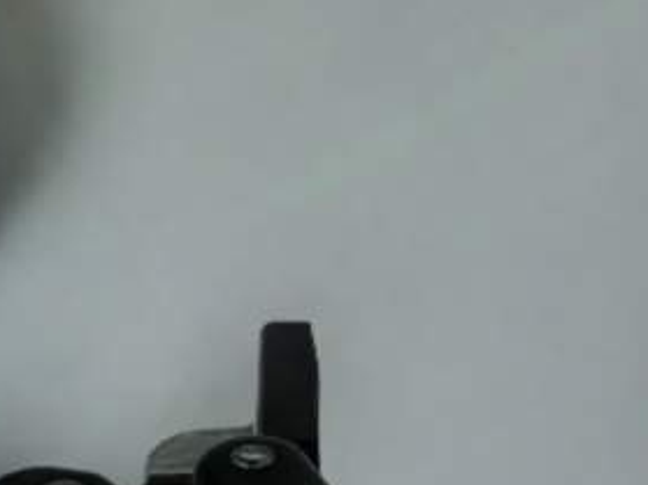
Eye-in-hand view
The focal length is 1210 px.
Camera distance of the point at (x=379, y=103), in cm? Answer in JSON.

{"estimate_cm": 24.8}

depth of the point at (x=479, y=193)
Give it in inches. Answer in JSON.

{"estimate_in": 9.8}

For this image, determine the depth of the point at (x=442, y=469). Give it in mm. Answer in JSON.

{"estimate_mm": 272}

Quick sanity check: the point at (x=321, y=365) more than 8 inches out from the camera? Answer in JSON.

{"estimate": true}

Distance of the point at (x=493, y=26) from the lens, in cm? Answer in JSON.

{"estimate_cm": 23.9}

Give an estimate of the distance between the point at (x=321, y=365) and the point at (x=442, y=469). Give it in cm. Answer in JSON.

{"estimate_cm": 3.6}

